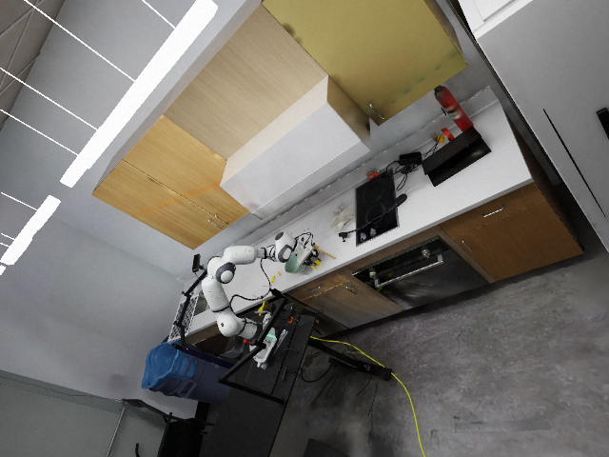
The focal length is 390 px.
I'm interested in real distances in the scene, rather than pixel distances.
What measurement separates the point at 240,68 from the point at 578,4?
1239 mm

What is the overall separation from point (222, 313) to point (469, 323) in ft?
5.217

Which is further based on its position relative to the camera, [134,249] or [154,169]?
[134,249]

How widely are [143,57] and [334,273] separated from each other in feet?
5.457

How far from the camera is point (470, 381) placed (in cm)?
236.7

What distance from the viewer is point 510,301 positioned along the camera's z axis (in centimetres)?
243.6

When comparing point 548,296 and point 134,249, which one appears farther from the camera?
point 134,249

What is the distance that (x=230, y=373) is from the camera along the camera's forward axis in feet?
6.291

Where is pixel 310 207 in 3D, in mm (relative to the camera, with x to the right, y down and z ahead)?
(46, -160, 2920)

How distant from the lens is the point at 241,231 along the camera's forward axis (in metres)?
3.248

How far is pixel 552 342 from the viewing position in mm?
2160

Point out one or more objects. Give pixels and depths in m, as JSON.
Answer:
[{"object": "cupboard door", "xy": [348, 309], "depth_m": 2.882}, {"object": "cabinet door", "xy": [201, 177], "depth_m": 2.291}, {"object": "oven door", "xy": [435, 270], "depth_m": 2.367}, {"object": "drawer", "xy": [504, 205], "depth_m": 1.920}]

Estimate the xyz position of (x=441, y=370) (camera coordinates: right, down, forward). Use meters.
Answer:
(0.886, 0.923, 2.531)

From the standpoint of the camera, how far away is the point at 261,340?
6.002 feet

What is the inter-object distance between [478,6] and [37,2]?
1608mm

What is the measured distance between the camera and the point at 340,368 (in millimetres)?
3134

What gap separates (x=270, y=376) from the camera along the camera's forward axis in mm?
2348

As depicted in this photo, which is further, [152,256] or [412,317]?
[152,256]
